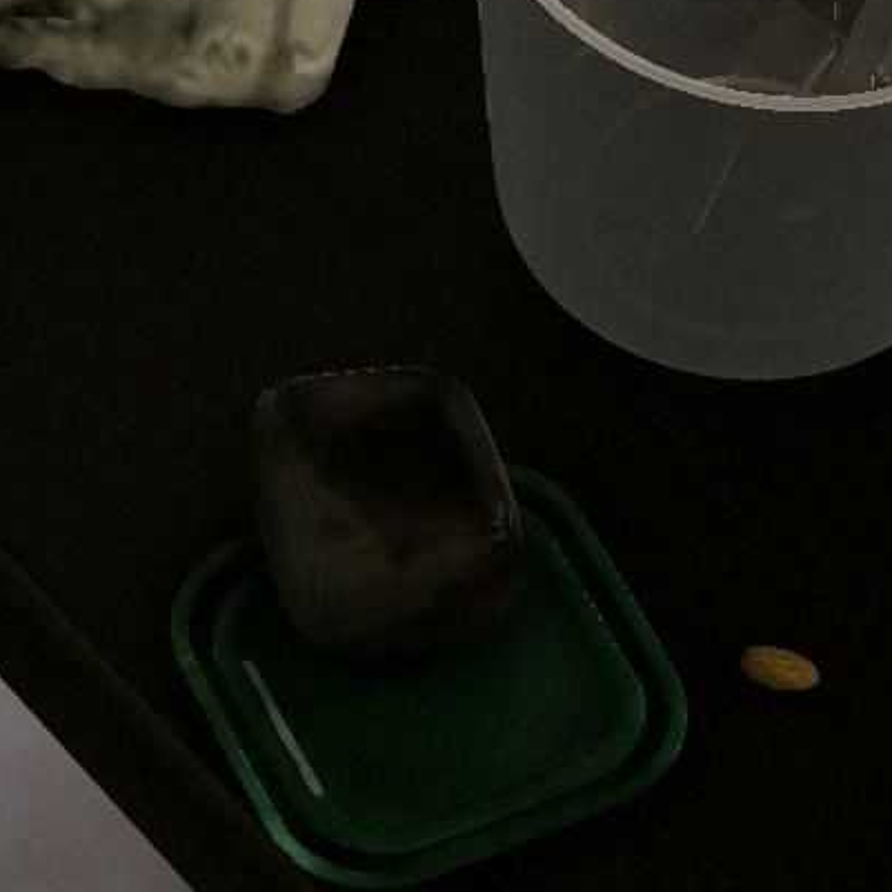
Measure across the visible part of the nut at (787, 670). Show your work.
Actual size ≈ 1.6 cm
Endpoints: (740, 661), (818, 677)
Size in pixels = √((818 - 740)² + (677 - 661)²) = 80 px
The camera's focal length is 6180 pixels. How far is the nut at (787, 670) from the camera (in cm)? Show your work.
Distance = focal length × actual size / size in pixels = 6180 × 1.6 / 80 = 123.6 cm
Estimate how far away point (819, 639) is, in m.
1.267
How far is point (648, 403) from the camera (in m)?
1.304
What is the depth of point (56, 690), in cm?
135.0
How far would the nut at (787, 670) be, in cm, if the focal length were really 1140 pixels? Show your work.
Distance = focal length × actual size / size in pixels = 1140 × 1.6 / 80 = 22.8 cm
